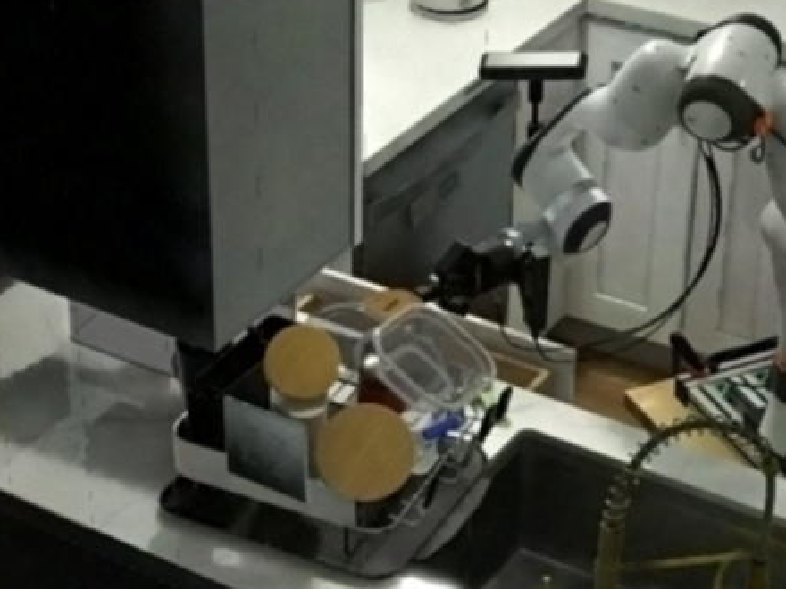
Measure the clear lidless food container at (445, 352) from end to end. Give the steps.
Physical span: about 16.1 cm
Edge pixels: (387, 320), (469, 402)
Span in the image = sqrt((469 - 387)^2 + (402 - 320)^2) = 116 px
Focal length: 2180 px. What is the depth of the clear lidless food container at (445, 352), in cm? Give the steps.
Distance = focal length * physical span / span in the image = 2180 * 16.1 / 116 = 302.6 cm
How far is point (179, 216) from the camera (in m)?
2.64
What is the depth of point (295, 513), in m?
3.03
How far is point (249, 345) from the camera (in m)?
3.15
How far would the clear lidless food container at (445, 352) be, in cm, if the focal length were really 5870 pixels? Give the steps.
Distance = focal length * physical span / span in the image = 5870 * 16.1 / 116 = 814.7 cm
